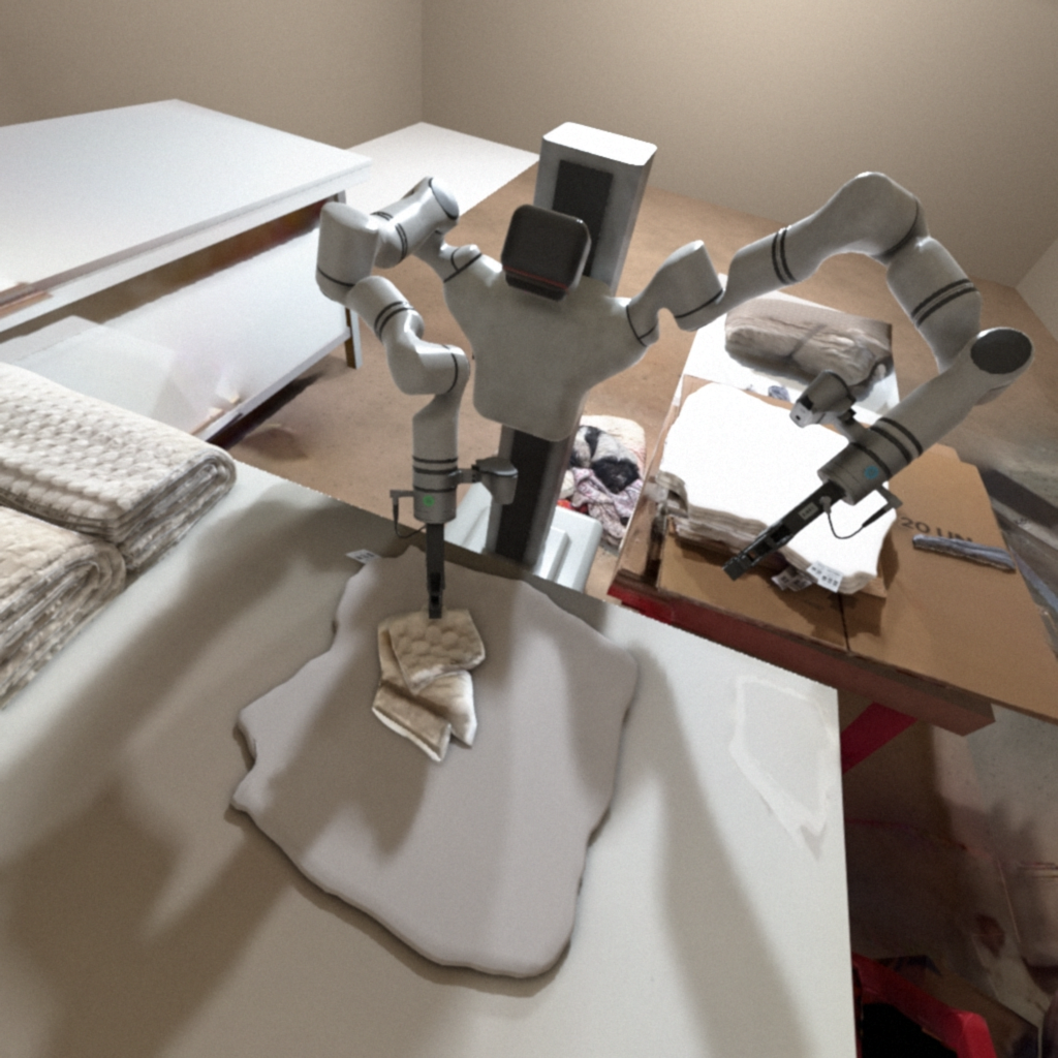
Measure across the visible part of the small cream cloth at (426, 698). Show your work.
True size ~ 17.1 cm
Edge pixels: (423, 750), (432, 619)
Size in pixels = sqrt((432 - 423)**2 + (750 - 619)**2) = 131 px
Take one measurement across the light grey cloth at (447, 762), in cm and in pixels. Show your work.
True size ~ 45.3 cm
Edge pixels: (353, 905), (553, 602)
Size in pixels = sqrt((553 - 353)**2 + (905 - 602)**2) = 363 px
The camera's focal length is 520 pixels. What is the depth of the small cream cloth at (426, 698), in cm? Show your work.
Depth = focal length * true size / size in pixels = 520 * 17.1 / 131 = 67.9 cm
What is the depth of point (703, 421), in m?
1.146
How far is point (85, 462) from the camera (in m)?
0.747
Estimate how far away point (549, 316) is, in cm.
83.7
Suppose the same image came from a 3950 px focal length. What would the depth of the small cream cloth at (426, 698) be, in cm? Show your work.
Depth = focal length * true size / size in pixels = 3950 * 17.1 / 131 = 515.6 cm
